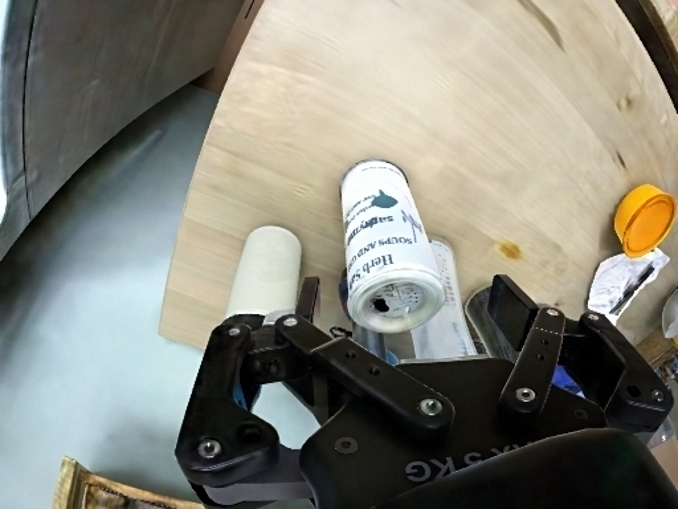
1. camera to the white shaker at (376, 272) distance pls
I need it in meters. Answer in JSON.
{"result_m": 0.149}
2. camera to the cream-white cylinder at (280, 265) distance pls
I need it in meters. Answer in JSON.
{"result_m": 0.231}
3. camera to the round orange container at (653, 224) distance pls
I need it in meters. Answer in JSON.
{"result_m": 0.229}
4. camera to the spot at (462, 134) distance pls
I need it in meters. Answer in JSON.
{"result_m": 0.213}
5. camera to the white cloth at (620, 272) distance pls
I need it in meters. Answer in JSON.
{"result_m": 0.319}
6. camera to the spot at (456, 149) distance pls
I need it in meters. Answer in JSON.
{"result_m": 0.221}
